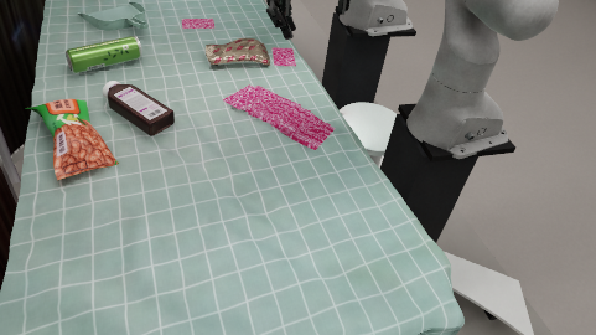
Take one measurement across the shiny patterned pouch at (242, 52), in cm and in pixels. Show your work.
Physical span ≈ 15.0 cm
Edge pixels: (205, 52), (267, 52)
Apparent span = 267 − 205 = 62 px
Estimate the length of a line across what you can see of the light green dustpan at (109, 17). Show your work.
Physical span ≈ 15.1 cm
Edge pixels: (84, 19), (144, 15)
Apparent span = √((144 − 84)² + (19 − 15)²) = 60 px
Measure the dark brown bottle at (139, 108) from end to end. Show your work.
Physical span ≈ 14.5 cm
Edge pixels: (110, 89), (167, 127)
Apparent span = √((167 − 110)² + (127 − 89)²) = 69 px
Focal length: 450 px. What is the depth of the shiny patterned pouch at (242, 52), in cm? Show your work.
Distance = focal length × physical span / apparent span = 450 × 15.0 / 62 = 108.9 cm
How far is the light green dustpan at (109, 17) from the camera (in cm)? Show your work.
Distance = focal length × physical span / apparent span = 450 × 15.1 / 60 = 113.2 cm
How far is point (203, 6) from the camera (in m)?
1.320
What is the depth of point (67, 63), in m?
1.020
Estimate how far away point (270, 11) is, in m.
1.014
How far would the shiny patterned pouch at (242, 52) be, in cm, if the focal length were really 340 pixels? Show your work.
Distance = focal length × physical span / apparent span = 340 × 15.0 / 62 = 82.3 cm
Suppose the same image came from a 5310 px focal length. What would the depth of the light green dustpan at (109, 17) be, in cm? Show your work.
Distance = focal length × physical span / apparent span = 5310 × 15.1 / 60 = 1336.3 cm
